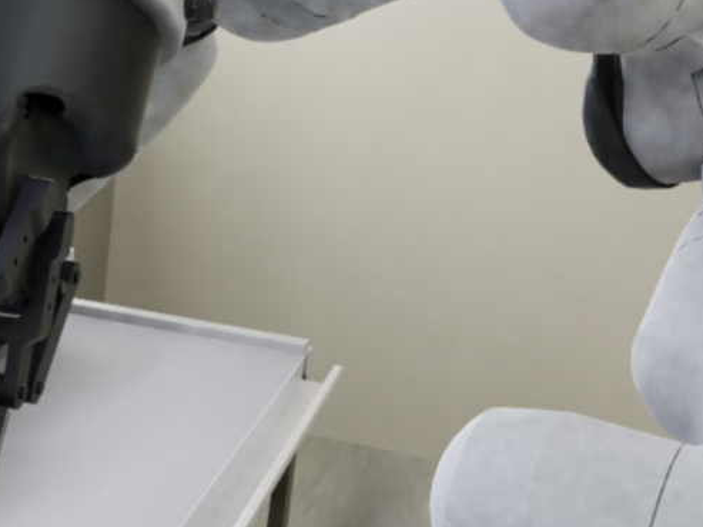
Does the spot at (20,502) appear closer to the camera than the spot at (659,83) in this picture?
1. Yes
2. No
2
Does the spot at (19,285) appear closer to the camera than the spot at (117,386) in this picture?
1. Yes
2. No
1
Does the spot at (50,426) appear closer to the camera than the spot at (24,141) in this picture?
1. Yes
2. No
2
